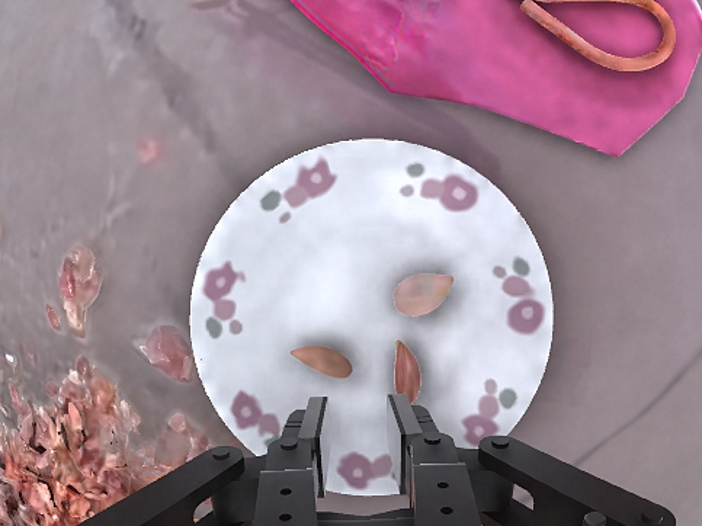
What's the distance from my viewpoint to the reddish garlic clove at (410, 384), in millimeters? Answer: Approximately 172 mm.
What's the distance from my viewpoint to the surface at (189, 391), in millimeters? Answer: Approximately 191 mm.
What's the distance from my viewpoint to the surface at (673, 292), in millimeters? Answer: Approximately 182 mm.
